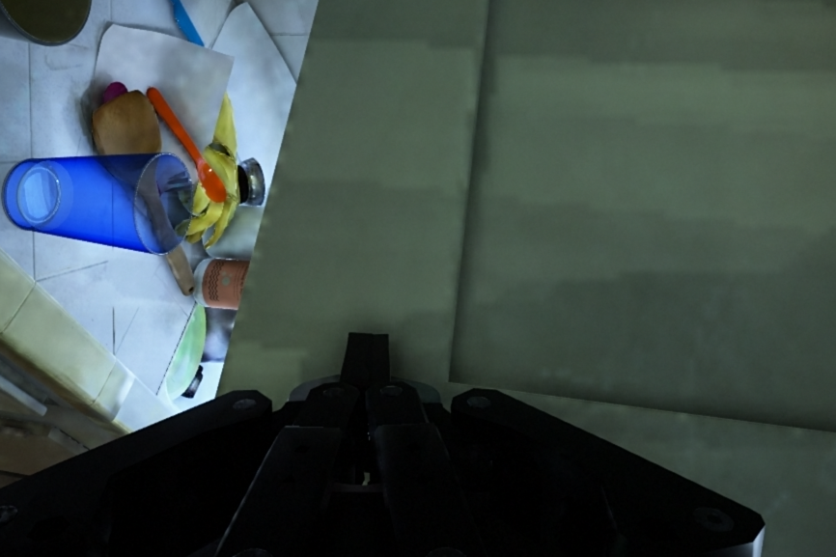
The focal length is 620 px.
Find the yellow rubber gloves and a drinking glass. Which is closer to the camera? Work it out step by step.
Yellow rubber gloves: at (207, 213), depth ≈ 75.4 cm
Drinking glass: at (152, 218), depth ≈ 56.4 cm
Comparison: 56.4 < 75.4
Answer: drinking glass
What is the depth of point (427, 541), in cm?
8.4
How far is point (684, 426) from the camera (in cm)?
16.5
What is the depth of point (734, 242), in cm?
19.0
